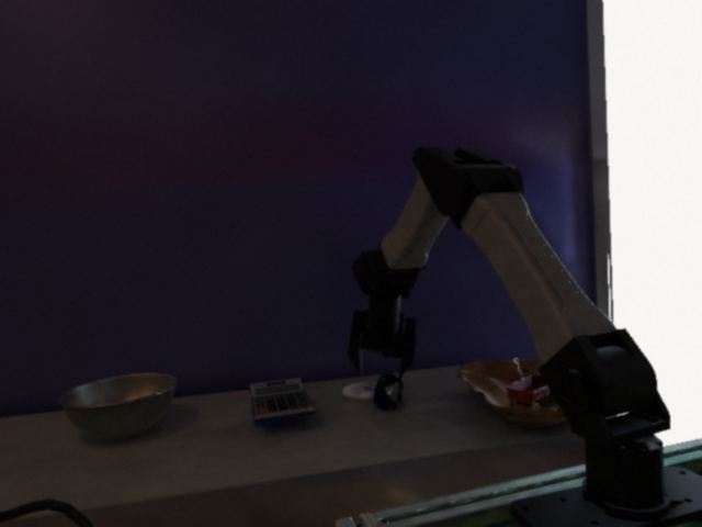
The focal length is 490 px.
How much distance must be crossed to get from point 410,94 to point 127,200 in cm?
68.6

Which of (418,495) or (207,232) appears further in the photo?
(207,232)

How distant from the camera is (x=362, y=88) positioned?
45.44 inches

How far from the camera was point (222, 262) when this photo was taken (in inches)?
43.10

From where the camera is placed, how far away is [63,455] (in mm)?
792

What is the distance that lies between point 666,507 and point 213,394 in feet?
2.85

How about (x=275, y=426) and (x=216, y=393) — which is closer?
(x=275, y=426)

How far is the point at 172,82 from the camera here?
3.475ft

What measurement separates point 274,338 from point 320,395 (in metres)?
0.18

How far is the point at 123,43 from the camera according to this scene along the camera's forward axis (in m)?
1.03

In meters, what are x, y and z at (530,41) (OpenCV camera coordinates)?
(0.454, -0.562, 1.249)

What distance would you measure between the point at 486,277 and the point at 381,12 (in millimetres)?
684

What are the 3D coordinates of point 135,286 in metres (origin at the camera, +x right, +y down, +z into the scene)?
(-0.461, 0.048, 1.056)

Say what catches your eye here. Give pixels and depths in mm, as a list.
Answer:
- silver calculator (273, 393): 911 mm
- sunglasses (377, 399): 925 mm
- red wagon (524, 390): 859 mm
- metal bowl (123, 416): 808 mm

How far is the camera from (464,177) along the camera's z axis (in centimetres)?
57.0

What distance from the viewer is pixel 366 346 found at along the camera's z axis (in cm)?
90.8

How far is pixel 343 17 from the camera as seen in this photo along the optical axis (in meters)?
1.14

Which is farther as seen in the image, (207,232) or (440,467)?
(207,232)
